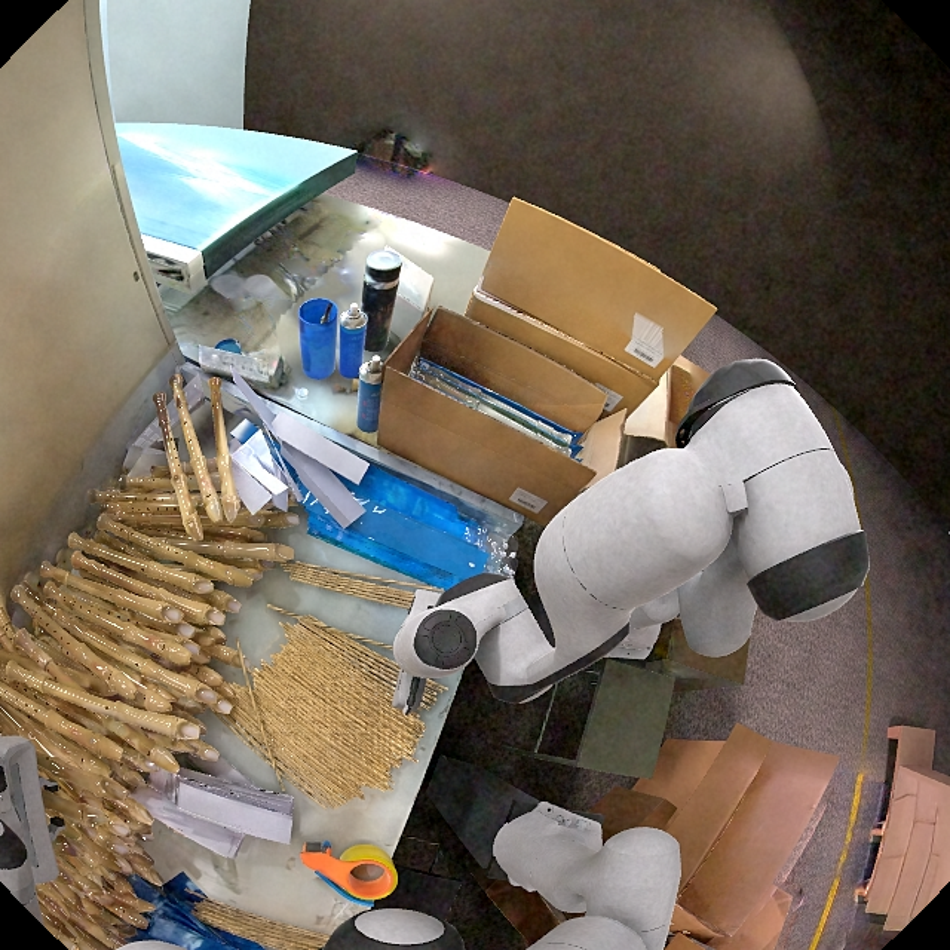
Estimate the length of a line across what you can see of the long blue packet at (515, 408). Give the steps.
Real span ≈ 34.3 cm
Endpoints: (414, 359), (578, 439)
Span in the image = √((578 - 414)² + (439 - 359)²) = 182 px
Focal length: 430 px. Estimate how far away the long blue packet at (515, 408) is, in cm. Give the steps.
Depth = focal length · real span / span in the image = 430 · 34.3 / 182 = 81.0 cm
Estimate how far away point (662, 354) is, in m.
0.66
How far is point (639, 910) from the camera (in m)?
0.28
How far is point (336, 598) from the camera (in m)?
0.73
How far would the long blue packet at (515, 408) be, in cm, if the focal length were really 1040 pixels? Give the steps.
Depth = focal length · real span / span in the image = 1040 · 34.3 / 182 = 196.0 cm
